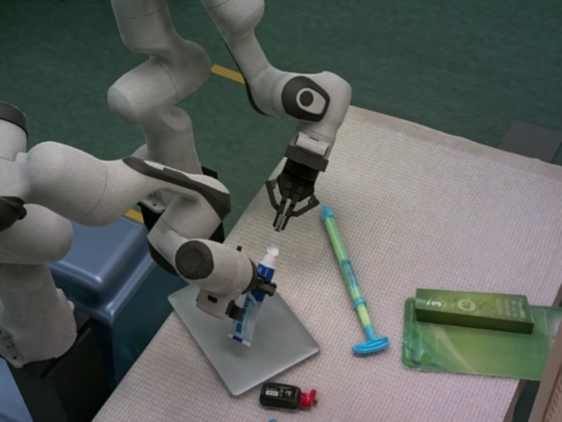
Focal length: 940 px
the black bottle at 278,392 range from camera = 6.2 feet
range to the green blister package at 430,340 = 6.6 feet
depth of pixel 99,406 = 7.3 feet
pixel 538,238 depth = 7.2 feet
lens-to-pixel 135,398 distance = 6.4 feet
